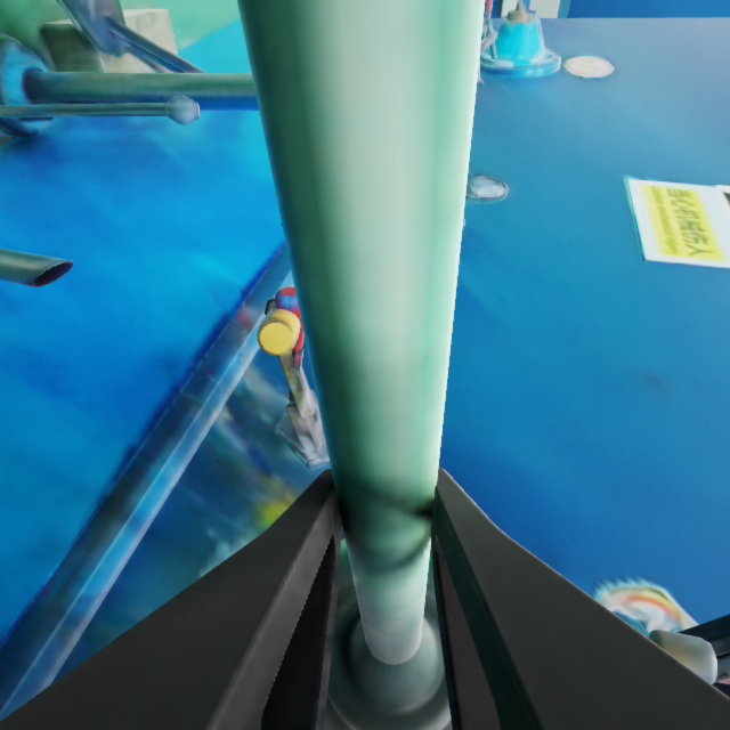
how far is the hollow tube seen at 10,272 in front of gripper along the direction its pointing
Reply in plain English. Looks like 0.209 m.
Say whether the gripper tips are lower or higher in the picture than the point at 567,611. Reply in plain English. The gripper tips are higher in the picture.
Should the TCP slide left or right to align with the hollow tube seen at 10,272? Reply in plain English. Easy: left.
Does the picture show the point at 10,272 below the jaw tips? No.
